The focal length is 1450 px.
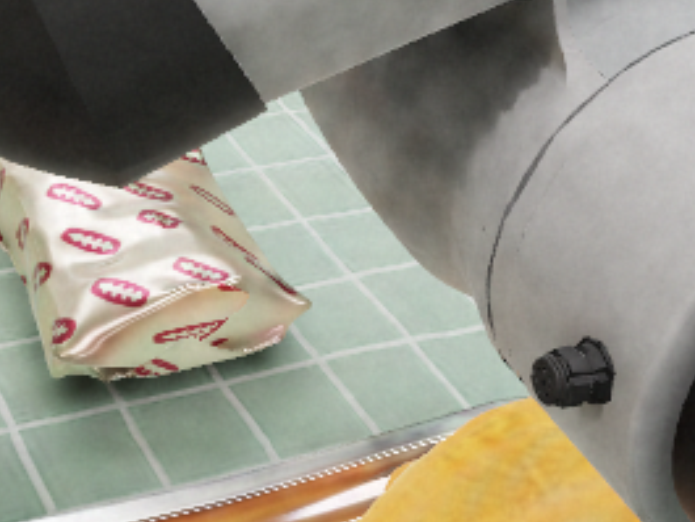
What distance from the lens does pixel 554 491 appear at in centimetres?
36.7

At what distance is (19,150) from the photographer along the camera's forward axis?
0.777 ft

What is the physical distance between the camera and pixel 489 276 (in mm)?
272

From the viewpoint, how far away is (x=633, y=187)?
0.795 ft

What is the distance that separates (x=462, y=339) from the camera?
55.8cm

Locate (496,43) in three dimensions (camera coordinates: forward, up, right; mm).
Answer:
(282, 42, 29)

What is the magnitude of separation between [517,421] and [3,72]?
0.207 m

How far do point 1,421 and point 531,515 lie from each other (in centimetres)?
20.5

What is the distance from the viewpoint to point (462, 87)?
0.937 ft

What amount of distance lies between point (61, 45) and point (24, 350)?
0.329 m

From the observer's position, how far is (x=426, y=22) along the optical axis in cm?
25.2

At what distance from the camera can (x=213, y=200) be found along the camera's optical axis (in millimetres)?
582

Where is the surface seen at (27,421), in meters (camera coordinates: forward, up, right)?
(0.490, -0.055, -0.109)

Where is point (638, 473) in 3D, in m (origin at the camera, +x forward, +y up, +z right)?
(0.244, -0.035, 0.048)

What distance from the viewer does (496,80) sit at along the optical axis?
0.280 metres

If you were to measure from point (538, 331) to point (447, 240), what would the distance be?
4.3cm
